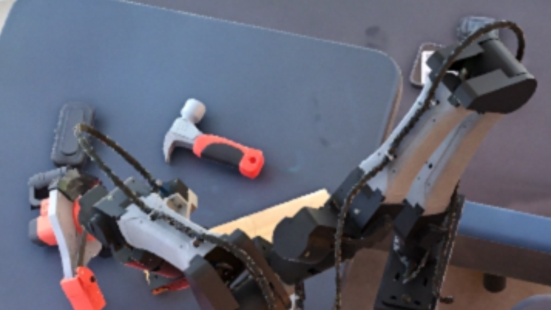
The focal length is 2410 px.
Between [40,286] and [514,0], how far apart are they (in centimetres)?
101.9

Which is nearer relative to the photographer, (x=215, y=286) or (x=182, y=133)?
(x=215, y=286)

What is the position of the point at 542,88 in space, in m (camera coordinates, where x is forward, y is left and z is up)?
(3.888, -0.430, 0.107)

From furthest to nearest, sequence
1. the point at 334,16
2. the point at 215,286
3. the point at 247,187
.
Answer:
the point at 334,16, the point at 247,187, the point at 215,286

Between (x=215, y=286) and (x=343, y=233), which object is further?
(x=343, y=233)

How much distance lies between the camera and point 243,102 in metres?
3.582

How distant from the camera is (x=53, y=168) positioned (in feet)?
11.592

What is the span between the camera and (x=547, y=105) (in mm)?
3870

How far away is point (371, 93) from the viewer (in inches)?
140.99

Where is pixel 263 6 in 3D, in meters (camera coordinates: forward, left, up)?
(4.002, 0.020, 0.246)

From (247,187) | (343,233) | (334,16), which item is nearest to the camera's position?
(343,233)

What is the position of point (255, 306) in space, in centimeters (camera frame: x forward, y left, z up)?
(297.7, 2.5, -18.7)

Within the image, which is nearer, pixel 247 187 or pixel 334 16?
pixel 247 187

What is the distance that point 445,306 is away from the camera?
4193mm

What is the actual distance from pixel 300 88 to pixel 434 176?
0.409m

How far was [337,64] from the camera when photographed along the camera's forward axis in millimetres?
3613

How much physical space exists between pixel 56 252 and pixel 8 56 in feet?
1.173

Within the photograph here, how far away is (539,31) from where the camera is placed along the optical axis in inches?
155.52

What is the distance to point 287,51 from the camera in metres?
3.629

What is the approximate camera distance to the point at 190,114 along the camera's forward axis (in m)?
3.541

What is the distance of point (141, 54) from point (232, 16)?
38.8 cm

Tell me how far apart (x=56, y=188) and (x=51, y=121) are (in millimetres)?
234

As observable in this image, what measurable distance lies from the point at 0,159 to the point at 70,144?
10.8cm
